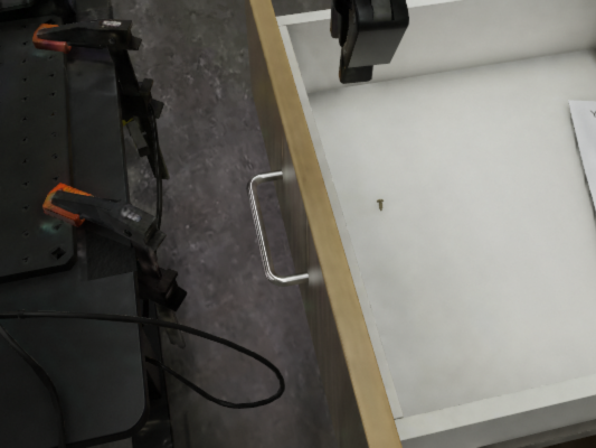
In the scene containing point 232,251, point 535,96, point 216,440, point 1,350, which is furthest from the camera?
point 232,251

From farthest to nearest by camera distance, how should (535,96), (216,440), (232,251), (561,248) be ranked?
(232,251), (216,440), (535,96), (561,248)

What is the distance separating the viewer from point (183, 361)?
1261mm

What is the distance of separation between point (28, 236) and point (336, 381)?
28.1 cm

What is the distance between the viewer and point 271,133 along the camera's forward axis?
1.918 ft

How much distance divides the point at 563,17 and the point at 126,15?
4.614 ft

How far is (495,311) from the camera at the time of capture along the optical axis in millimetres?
540

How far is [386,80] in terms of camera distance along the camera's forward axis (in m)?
0.68

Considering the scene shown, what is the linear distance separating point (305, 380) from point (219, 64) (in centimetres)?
87.7

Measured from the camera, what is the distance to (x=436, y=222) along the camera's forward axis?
588 mm

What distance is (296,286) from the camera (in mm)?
1348

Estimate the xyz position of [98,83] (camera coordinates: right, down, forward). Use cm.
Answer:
(-19.7, -13.9, 64.3)

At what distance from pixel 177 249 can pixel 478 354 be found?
96.7 cm

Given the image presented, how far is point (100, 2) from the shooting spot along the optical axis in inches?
27.83

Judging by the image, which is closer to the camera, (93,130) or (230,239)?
(93,130)

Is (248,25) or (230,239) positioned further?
(230,239)

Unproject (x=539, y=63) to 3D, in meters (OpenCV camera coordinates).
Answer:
(0.263, -0.175, 0.698)

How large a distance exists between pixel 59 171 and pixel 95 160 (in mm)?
35

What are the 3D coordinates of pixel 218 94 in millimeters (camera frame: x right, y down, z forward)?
(-201, -327, 1636)

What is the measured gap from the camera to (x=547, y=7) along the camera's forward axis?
0.64 m

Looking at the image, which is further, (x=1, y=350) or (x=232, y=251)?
(x=232, y=251)

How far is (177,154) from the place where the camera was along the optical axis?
5.035 feet

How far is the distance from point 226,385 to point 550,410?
89.1 cm
